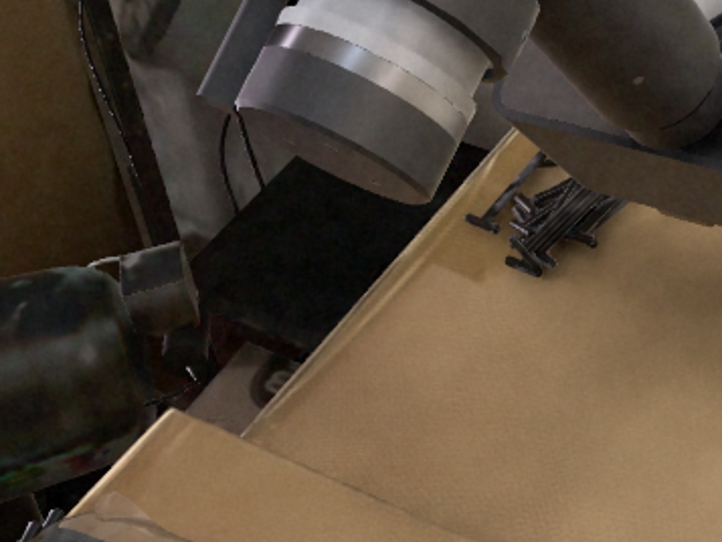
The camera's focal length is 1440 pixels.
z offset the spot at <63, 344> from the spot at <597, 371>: 0.26 meters
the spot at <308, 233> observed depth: 1.43 meters
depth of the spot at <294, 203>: 1.47 meters
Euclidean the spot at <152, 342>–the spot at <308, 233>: 0.41 meters
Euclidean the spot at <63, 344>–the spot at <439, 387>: 0.32 meters
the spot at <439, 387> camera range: 0.62 meters
